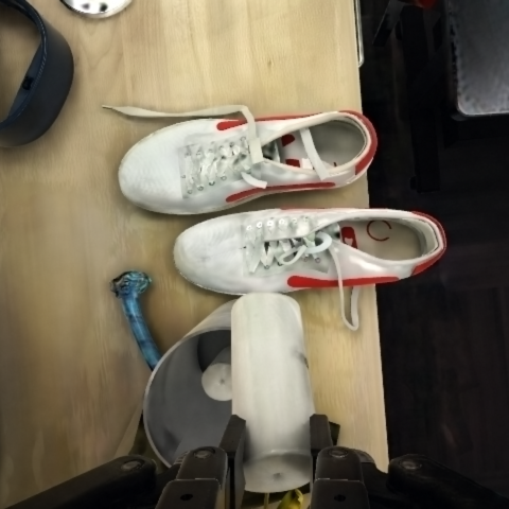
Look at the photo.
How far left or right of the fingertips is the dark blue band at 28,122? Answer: left by 23.7 cm
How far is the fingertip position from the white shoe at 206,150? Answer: ~26.2 cm
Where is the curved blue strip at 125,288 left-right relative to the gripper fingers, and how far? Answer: left by 15.2 cm
